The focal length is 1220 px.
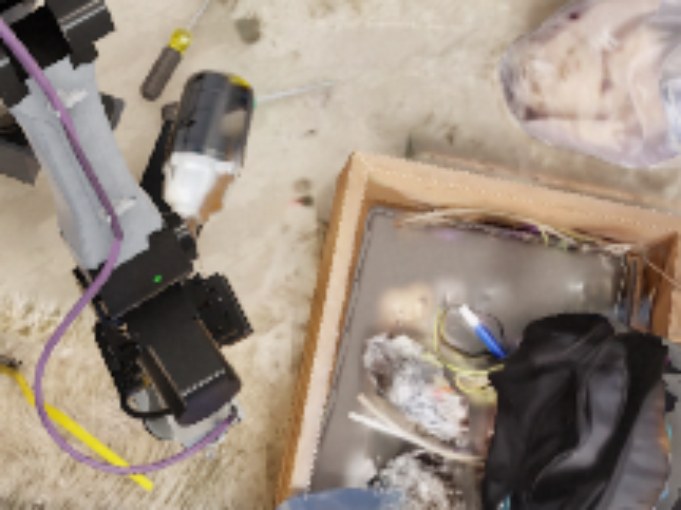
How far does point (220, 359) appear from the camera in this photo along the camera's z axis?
899 millimetres

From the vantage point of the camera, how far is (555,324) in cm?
124.3

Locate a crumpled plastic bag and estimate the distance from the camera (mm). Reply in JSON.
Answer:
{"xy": [416, 391], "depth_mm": 1201}

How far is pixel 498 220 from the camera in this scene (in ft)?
4.33

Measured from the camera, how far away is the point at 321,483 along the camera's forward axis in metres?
1.21

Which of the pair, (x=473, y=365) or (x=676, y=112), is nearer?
(x=676, y=112)

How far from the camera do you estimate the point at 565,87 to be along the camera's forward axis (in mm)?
1279

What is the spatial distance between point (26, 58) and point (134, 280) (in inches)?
8.66

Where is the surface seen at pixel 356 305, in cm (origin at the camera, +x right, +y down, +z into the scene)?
(1.5, 5.1, 126.1)

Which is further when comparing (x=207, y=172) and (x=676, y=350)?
(x=676, y=350)

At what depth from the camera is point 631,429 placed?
112.8 cm

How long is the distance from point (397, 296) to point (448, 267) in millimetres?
61

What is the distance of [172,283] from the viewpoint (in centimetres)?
87.2

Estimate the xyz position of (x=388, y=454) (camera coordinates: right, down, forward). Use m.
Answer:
(0.044, 0.194, 1.231)

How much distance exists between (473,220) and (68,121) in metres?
0.69

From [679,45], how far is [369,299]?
0.38 metres

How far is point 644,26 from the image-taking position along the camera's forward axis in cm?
123.6

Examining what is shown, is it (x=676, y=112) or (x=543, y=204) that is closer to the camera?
(x=676, y=112)

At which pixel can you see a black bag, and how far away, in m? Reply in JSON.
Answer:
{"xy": [571, 378], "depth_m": 1.177}
